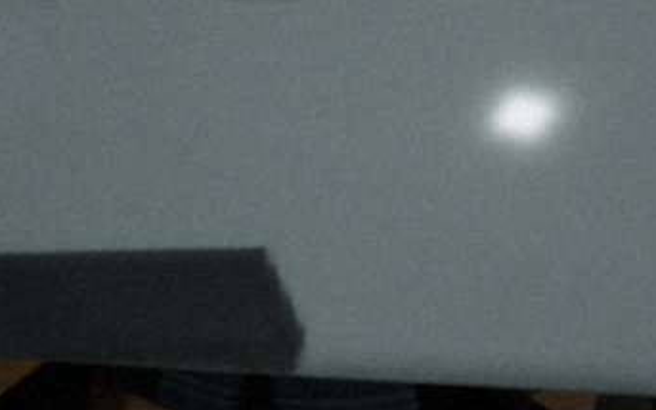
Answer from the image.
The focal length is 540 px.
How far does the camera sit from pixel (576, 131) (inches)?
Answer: 2.7 in.
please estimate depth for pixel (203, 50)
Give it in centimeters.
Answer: 6.8 cm.
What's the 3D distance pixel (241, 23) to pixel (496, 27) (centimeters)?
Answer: 3.2 cm.
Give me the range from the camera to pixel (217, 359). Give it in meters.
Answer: 0.067 m.
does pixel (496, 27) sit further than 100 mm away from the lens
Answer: No.
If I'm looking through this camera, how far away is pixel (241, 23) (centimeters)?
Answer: 6.8 cm.
